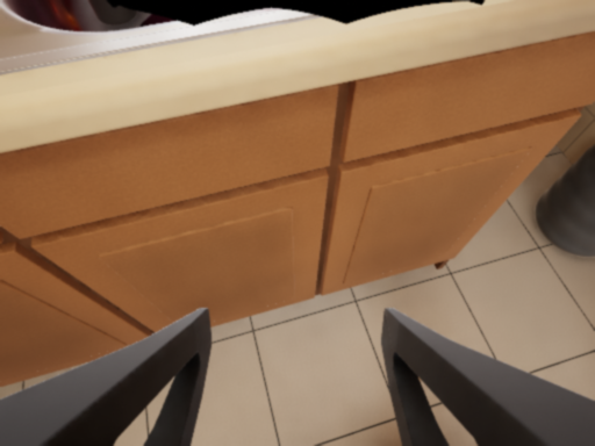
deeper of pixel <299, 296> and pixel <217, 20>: Pixel <299, 296>
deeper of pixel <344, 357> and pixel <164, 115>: Pixel <344, 357>
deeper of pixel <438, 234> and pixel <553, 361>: Pixel <553, 361>
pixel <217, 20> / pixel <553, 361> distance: 120 centimeters
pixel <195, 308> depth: 81 centimeters
